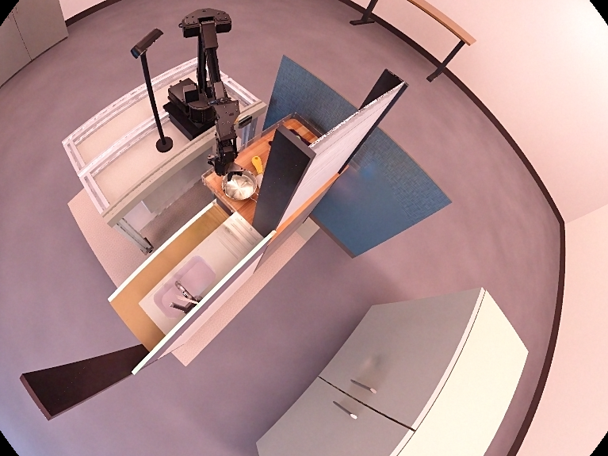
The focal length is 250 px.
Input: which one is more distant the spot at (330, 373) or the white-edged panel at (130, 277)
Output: The spot at (330, 373) is further.
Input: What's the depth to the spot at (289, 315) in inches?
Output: About 43.4 in.
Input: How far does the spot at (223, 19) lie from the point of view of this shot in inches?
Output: It's roughly 14.8 in from the lens.
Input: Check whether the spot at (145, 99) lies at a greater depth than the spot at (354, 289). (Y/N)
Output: N
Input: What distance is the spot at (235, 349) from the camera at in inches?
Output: 38.8 in, roughly.
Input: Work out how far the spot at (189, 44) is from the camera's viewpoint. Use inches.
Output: Its depth is about 60.1 in.
